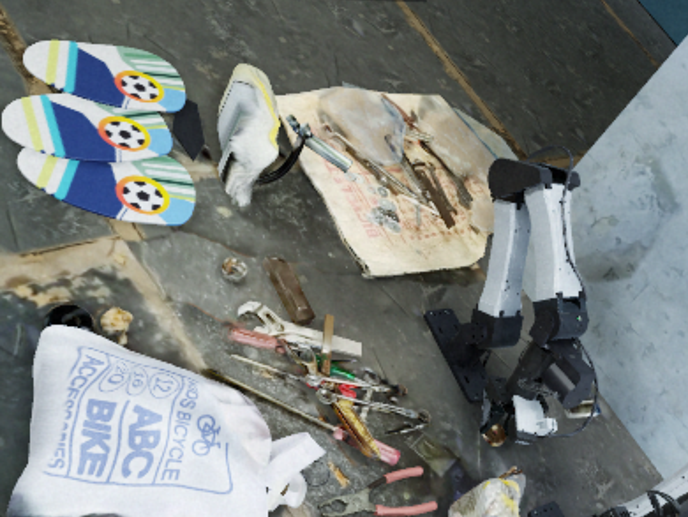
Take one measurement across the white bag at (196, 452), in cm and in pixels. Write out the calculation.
True size ≈ 34.2 cm
Edge pixels: (30, 423), (299, 471)
Size in the image = √((299 - 30)² + (471 - 423)²) = 273 px
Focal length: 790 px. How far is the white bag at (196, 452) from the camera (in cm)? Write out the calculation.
Distance from the camera = focal length × true size / size in the image = 790 × 34.2 / 273 = 99.0 cm
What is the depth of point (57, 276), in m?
1.152
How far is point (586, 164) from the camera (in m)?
1.503
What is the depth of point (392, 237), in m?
1.554
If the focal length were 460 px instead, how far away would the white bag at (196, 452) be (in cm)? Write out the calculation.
Distance from the camera = focal length × true size / size in the image = 460 × 34.2 / 273 = 57.6 cm
